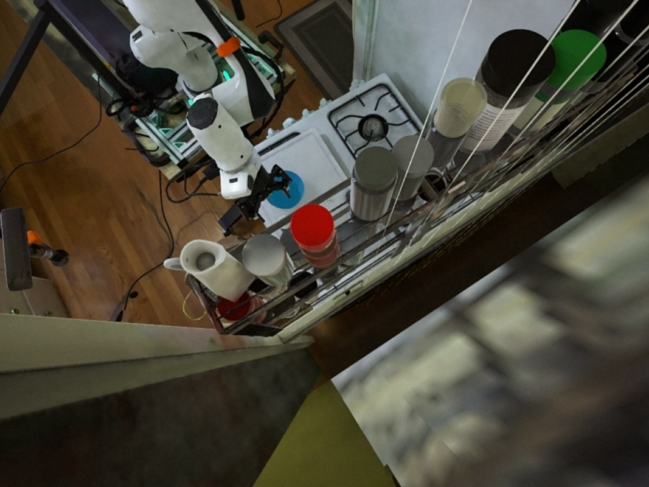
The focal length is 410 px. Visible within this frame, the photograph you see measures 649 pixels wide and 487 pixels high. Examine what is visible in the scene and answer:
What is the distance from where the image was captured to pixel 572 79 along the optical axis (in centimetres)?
41.1

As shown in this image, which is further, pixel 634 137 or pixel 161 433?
pixel 634 137

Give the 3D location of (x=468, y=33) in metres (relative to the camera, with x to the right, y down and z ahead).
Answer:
(0.339, -0.497, 0.975)

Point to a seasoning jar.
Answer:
(265, 265)

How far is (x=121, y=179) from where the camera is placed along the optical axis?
2.353 m

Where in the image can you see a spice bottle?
(383, 175)

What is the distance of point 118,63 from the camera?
1.228m

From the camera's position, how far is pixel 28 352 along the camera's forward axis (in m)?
0.185

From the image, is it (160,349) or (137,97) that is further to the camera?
(137,97)

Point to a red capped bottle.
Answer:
(318, 231)

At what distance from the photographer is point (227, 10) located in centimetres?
155.3

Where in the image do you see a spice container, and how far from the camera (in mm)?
(454,111), 407 mm

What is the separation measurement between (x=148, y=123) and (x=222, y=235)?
90.5cm

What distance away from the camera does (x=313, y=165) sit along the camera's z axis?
1.278m

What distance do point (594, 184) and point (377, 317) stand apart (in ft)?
4.468

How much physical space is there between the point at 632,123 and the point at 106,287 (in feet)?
8.457

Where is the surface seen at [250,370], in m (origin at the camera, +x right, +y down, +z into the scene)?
(-0.138, 0.235, 0.753)

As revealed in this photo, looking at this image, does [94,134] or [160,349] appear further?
[94,134]

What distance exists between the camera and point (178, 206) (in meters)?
2.297

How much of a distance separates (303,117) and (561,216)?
1556 millimetres

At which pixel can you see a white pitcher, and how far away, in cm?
(221, 266), 40.3 cm

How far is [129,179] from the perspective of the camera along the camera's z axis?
7.710 feet
